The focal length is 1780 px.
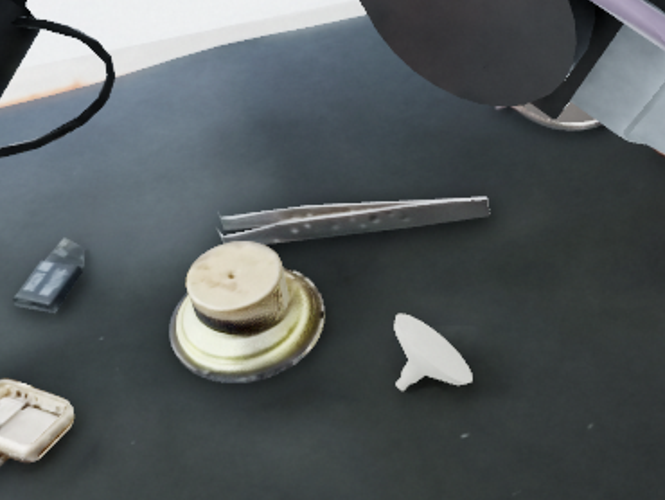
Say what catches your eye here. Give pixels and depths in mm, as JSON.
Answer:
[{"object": "white suction cup", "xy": [416, 335], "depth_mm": 687}, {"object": "silver tweezers", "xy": [363, 220], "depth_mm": 761}, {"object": "dark grey battery", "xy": [53, 286], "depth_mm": 765}, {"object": "beige smartwatch case", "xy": [15, 405], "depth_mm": 719}, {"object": "round beige cylinder", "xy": [248, 326], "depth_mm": 711}]

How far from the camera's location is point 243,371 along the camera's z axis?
0.715 meters

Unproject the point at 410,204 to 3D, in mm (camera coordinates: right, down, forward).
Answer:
(33, -20, 760)

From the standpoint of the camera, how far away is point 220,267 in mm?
722

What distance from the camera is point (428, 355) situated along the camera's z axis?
67.8cm

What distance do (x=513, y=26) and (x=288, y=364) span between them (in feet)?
0.995

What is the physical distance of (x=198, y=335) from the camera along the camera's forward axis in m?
0.721

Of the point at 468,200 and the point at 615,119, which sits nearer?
the point at 615,119

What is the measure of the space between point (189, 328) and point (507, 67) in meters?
0.307

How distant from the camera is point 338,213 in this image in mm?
767

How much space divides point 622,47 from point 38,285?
389 mm

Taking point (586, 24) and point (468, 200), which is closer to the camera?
point (586, 24)

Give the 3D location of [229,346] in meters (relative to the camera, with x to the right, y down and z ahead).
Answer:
(-0.042, 0.039, 0.714)

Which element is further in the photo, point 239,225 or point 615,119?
point 239,225

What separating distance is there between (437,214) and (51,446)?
0.191 meters

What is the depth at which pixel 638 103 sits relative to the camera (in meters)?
0.449

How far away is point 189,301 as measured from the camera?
0.736m

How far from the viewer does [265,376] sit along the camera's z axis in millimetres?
714
